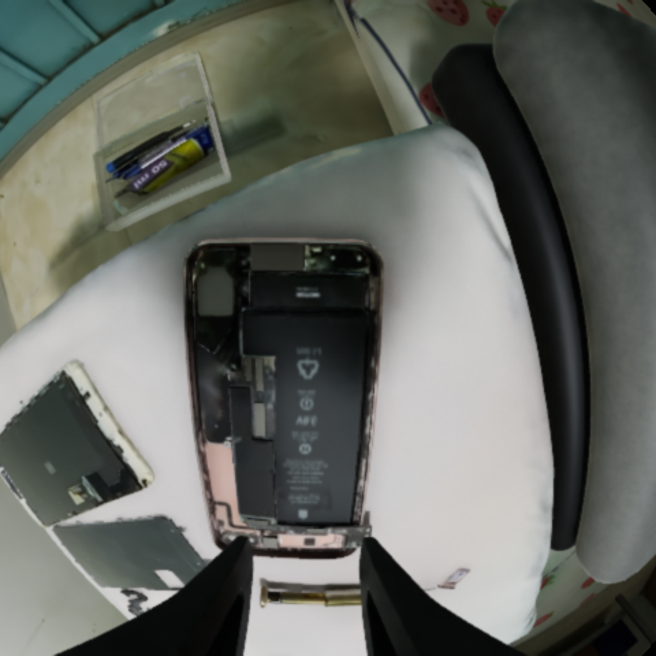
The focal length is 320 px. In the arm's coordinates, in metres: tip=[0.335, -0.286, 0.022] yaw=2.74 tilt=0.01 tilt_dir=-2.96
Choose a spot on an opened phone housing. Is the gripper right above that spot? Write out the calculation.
Opened phone housing: at (323, 309)
Going straight down, the gripper lands at: (307, 450)
Error right in the image ≈ 0.007 m
Error up in the image ≈ 0.061 m
Image right, in the arm's axes = (cos(yaw), sin(yaw)) = (cos(2.74), sin(2.74)) = (-0.920, 0.391)
Image up, in the arm's axes = (-sin(yaw), cos(yaw)) = (-0.391, -0.920)
Move = error right × image right + error up × image up = 0.007 × (-0.920, 0.391) + 0.061 × (-0.391, -0.920) = (-0.030, -0.053) m
New position = tip + move = (0.335, -0.286) + (-0.030, -0.053) = (0.305, -0.339) m
Distance to move = √((-0.030)² + (-0.053)²) = 0.061 m
Lined up (within 0.02 m)? 0.061 ≥ 0.02, so no
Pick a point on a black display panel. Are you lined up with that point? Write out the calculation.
Black display panel: at (49, 469)
Going straight down, the gripper lands at: (307, 450)
Error right in the image ≈ -0.162 m
Error up in the image ≈ -0.036 m
Image right, in the arm's axes = (cos(yaw), sin(yaw)) = (cos(2.74), sin(2.74)) = (-0.920, 0.391)
Image up, in the arm's axes = (-sin(yaw), cos(yaw)) = (-0.391, -0.920)
Move = error right × image right + error up × image up = -0.162 × (-0.920, 0.391) + (-0.036) × (-0.391, -0.920) = (0.163, -0.030) m
New position = tip + move = (0.335, -0.286) + (0.163, -0.030) = (0.498, -0.316) m
Distance to move = √(0.163² + (-0.030)²) = 0.166 m
Lined up (within 0.02 m)? 0.166 ≥ 0.02, so no
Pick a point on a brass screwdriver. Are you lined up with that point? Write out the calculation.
Brass screwdriver: at (332, 595)
Going straight down, the gripper lands at: (307, 450)
Error right in the image ≈ 0.015 m
Error up in the image ≈ -0.111 m
Image right, in the arm's axes = (cos(yaw), sin(yaw)) = (cos(2.74), sin(2.74)) = (-0.920, 0.391)
Image up, in the arm's axes = (-sin(yaw), cos(yaw)) = (-0.391, -0.920)
Move = error right × image right + error up × image up = 0.015 × (-0.920, 0.391) + (-0.111) × (-0.391, -0.920) = (0.030, 0.108) m
New position = tip + move = (0.335, -0.286) + (0.030, 0.108) = (0.365, -0.178) m
Distance to move = √(0.030² + 0.108²) = 0.112 m
Lined up (within 0.02 m)? 0.112 ≥ 0.02, so no
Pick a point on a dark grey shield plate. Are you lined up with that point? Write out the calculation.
Dark grey shield plate: at (112, 559)
Going straight down, the gripper lands at: (307, 450)
Error right in the image ≈ -0.138 m
Error up in the image ≈ -0.112 m
Image right, in the arm's axes = (cos(yaw), sin(yaw)) = (cos(2.74), sin(2.74)) = (-0.920, 0.391)
Image up, in the arm's axes = (-sin(yaw), cos(yaw)) = (-0.391, -0.920)
Move = error right × image right + error up × image up = -0.138 × (-0.920, 0.391) + (-0.112) × (-0.391, -0.920) = (0.171, 0.049) m
New position = tip + move = (0.335, -0.286) + (0.171, 0.049) = (0.506, -0.237) m
Distance to move = √(0.171² + 0.049²) = 0.178 m
Lined up (within 0.02 m)? 0.178 ≥ 0.02, so no
